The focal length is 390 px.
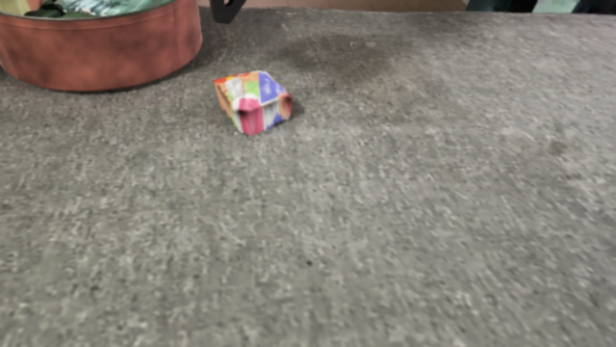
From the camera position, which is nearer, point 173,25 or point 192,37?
point 173,25

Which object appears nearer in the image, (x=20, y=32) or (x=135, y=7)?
(x=20, y=32)

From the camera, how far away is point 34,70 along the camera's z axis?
0.388 metres

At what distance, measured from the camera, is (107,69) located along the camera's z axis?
0.392 m

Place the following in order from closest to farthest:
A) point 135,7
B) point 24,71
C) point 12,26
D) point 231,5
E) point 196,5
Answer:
point 231,5 < point 12,26 < point 24,71 < point 135,7 < point 196,5

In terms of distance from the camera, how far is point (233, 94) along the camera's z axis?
367 millimetres

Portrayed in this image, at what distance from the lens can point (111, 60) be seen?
1.271ft

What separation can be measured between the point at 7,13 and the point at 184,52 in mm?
161

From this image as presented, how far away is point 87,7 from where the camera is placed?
42.6cm

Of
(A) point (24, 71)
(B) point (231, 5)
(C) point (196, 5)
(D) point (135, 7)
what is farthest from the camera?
(C) point (196, 5)

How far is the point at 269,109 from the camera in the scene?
36.8 centimetres

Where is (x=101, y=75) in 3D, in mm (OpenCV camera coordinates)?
(-211, -100, 395)

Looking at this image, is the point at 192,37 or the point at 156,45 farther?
the point at 192,37

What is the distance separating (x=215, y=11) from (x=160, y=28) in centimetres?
12.9

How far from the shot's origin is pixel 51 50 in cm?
37.0

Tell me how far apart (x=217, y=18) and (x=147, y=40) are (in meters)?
0.128

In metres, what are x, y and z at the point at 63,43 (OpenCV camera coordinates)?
(-0.232, -0.123, 0.365)

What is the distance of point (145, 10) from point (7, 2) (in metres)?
0.139

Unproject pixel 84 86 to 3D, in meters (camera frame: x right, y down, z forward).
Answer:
(-0.231, -0.090, 0.398)

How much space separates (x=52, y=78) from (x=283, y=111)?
23.8 cm

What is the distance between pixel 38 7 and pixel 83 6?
1.67 inches

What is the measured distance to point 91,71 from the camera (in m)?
0.389

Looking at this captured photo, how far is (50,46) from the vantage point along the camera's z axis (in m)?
0.367
